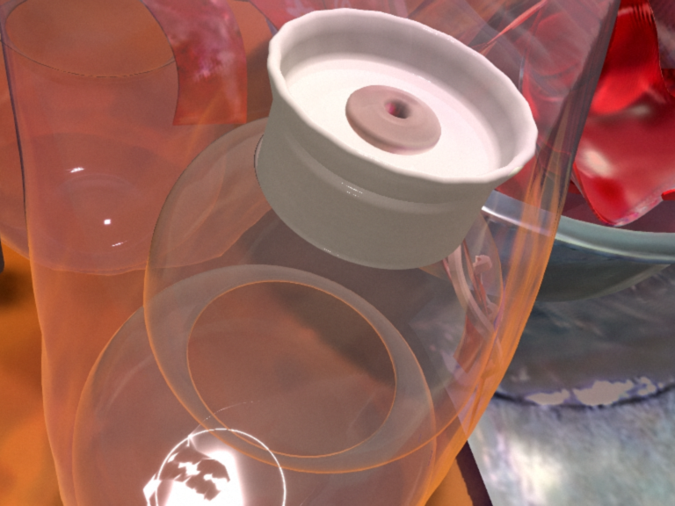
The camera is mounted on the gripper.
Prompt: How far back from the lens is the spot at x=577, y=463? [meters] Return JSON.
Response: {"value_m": 0.261}

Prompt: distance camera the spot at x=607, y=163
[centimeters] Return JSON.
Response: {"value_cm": 33.6}

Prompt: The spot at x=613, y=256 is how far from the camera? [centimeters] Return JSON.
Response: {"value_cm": 23.2}

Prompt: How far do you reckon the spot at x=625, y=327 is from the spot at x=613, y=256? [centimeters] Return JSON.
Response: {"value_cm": 9.2}

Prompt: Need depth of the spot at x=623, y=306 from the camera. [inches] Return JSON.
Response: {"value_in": 12.8}

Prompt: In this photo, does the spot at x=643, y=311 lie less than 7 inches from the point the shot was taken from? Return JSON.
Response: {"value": false}

